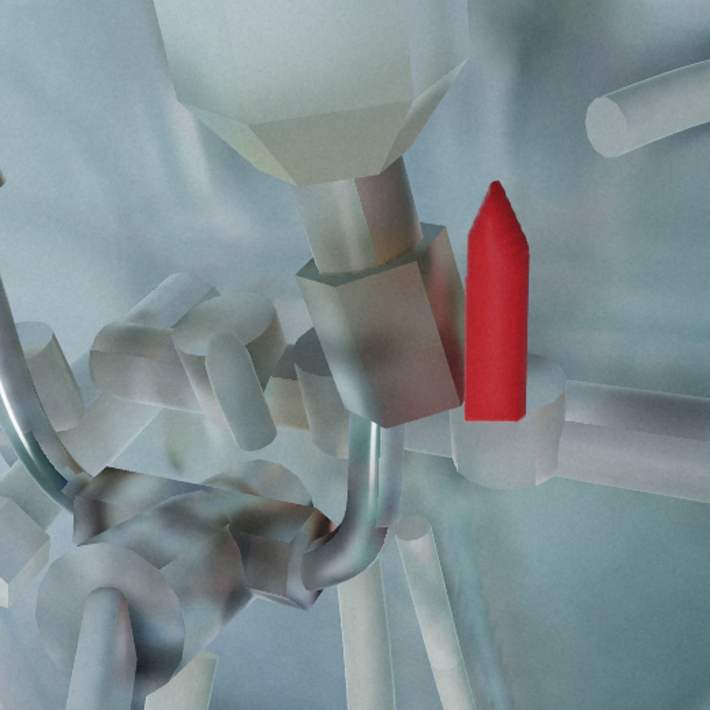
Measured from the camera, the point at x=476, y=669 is 41.8 cm away.
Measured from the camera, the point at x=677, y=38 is 24.5 cm away.
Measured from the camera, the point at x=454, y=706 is 35.1 cm away.
